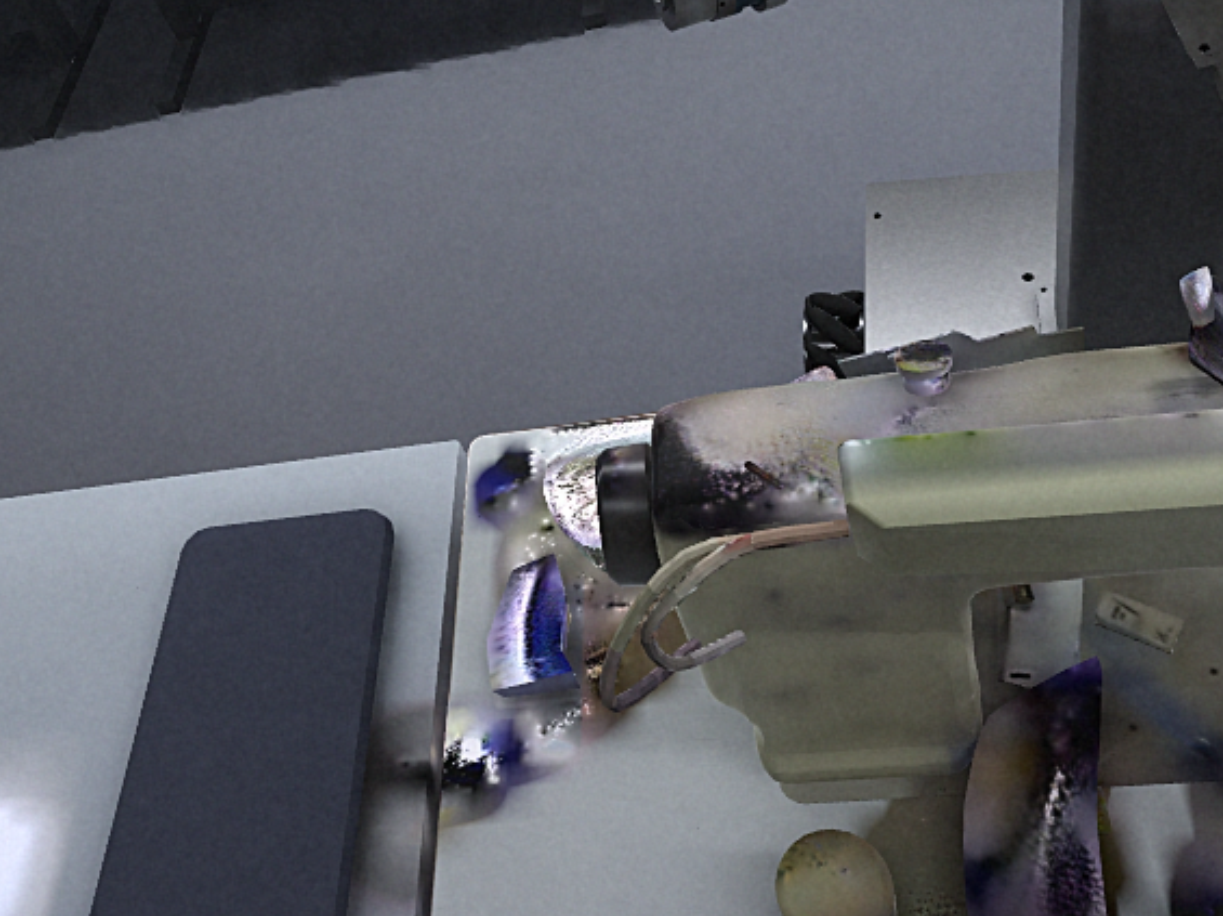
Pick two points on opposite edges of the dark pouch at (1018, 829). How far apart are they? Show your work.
Physical size ≈ 6.8 cm
Opposite edges: (963, 831), (1097, 827)
Size in the image = sqrt((1097 - 963)^2 + (831 - 827)^2) = 134 px
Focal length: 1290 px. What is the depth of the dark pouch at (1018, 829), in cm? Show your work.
Depth = focal length * physical size / size in the image = 1290 * 6.8 / 134 = 65.5 cm
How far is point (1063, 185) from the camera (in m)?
1.234
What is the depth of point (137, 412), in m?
2.197
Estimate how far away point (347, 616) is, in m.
0.890
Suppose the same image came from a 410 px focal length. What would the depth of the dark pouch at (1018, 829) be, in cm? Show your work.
Depth = focal length * physical size / size in the image = 410 * 6.8 / 134 = 20.8 cm
